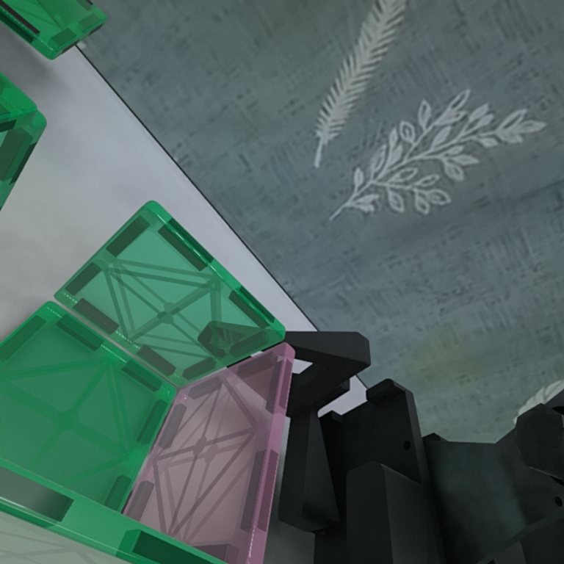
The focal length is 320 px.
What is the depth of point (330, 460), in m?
0.17
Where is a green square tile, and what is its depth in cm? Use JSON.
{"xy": [149, 286], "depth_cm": 12.8}
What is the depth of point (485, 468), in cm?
11.4
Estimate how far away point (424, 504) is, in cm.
11.7
